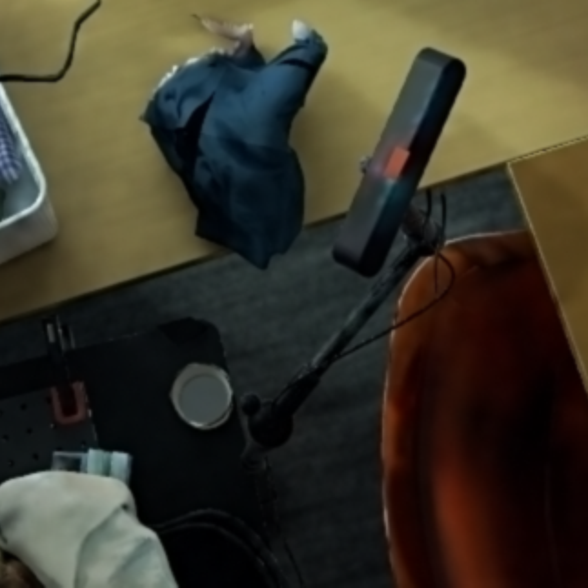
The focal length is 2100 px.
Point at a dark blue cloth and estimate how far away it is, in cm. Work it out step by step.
Location: (255, 210)
Endpoints: (210, 241), (241, 27)
Span in pixels = sqrt((241 - 210)^2 + (241 - 27)^2) = 216 px
True span ≈ 22.3 cm
Depth = focal length * true span / span in pixels = 2100 * 22.3 / 216 = 216.8 cm
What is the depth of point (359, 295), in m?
2.90
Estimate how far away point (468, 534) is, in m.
2.18
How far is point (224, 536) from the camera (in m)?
2.06
